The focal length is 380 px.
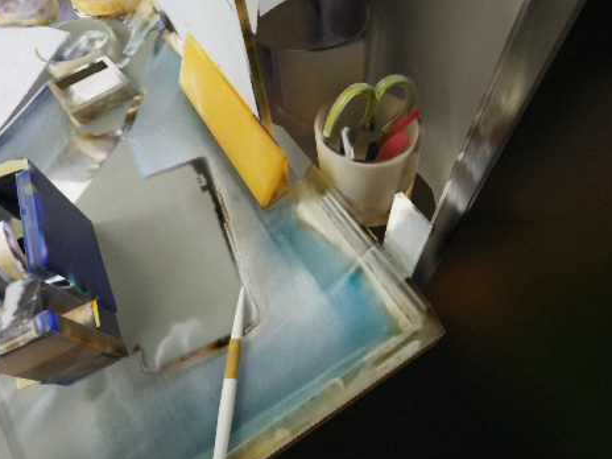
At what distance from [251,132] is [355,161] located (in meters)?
0.09

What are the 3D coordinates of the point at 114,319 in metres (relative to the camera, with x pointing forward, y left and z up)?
(0.266, 0.134, -0.063)

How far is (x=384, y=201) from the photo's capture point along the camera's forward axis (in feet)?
1.07

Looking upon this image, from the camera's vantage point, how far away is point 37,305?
0.803ft

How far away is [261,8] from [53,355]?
0.32 meters

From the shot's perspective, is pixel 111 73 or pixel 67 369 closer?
pixel 67 369

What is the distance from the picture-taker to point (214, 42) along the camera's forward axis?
0.986ft

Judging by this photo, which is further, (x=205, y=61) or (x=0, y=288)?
(x=205, y=61)

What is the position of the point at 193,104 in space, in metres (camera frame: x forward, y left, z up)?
(0.376, 0.111, 0.123)

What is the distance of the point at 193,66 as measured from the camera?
14.18 inches

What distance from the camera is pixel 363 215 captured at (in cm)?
34.6

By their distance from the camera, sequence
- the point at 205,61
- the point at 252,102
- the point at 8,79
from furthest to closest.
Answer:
the point at 8,79, the point at 205,61, the point at 252,102

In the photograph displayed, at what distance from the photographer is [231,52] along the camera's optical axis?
0.893 ft

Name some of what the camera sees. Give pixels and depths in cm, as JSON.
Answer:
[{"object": "box", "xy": [45, 325], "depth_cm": 18.8}, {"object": "yellow block", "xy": [224, 110], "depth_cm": 32.9}]

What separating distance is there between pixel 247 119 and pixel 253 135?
0.051ft

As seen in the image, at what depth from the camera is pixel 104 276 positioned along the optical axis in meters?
0.28

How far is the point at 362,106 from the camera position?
33.7 centimetres

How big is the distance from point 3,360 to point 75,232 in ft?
0.33
